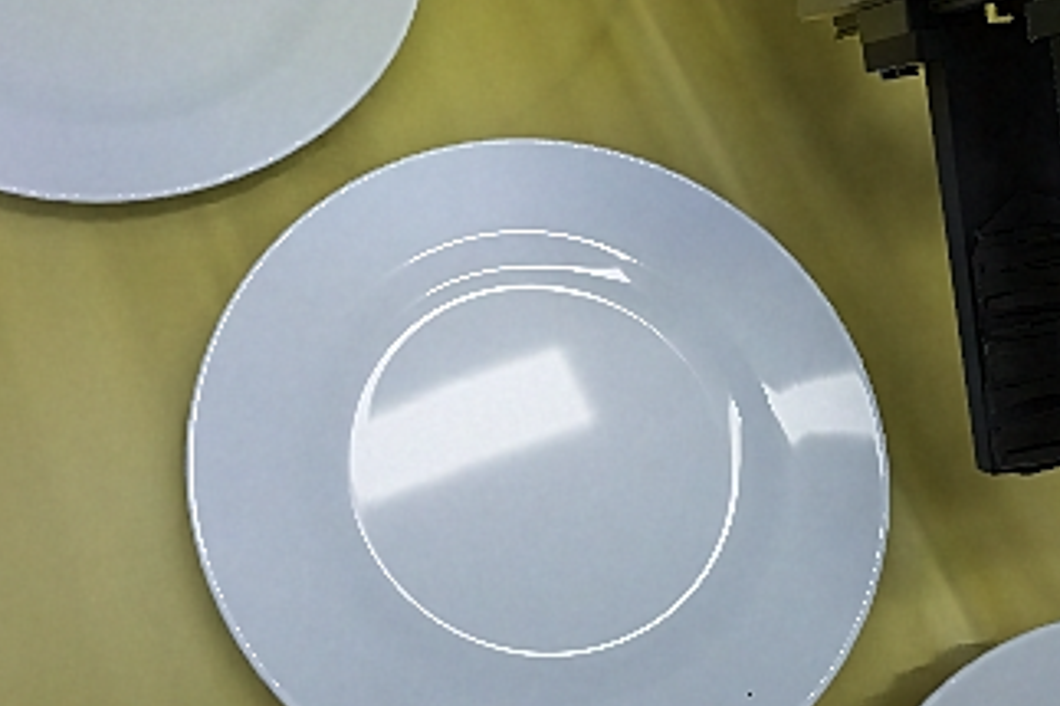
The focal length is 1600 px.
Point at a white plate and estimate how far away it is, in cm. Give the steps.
Pixel: (536, 385)
Edge pixels: (187, 479), (888, 479)
Size in pixels = 888 - 187 = 701 px
Actual size: about 14.3 cm
Depth = focal length * actual size / size in pixels = 1600 * 14.3 / 701 = 32.6 cm
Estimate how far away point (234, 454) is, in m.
0.318
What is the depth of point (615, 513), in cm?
33.1
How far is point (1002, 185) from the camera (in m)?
0.303
